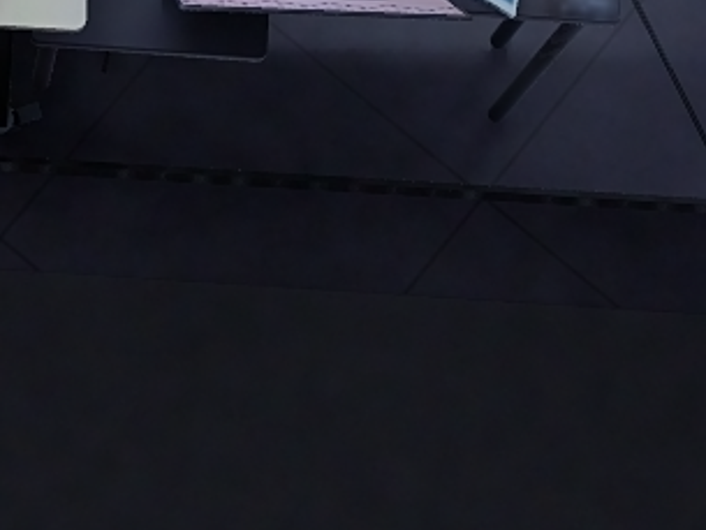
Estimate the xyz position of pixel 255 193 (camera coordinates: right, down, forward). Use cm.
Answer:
(-14.1, -10.4, 452.6)

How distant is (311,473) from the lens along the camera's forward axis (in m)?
4.46

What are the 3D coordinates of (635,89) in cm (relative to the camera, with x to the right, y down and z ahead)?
(41.8, -26.0, 464.0)

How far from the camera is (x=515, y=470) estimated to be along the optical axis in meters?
4.51

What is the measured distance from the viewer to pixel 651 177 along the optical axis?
4.62m

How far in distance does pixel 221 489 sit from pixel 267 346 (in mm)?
218

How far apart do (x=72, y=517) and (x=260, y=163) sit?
584mm

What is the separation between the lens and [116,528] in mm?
4409

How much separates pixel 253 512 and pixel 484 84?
72.3 centimetres

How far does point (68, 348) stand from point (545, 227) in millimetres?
722

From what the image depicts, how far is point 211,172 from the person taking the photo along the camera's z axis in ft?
14.63

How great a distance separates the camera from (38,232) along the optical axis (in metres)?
4.47

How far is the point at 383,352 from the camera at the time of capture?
4.51m

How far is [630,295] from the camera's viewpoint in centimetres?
458.3

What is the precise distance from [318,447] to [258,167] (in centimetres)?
41.7

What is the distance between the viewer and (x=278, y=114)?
4552 mm

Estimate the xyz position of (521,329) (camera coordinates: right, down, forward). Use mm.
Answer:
(245, 94, 4549)

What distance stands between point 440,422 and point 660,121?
0.56m
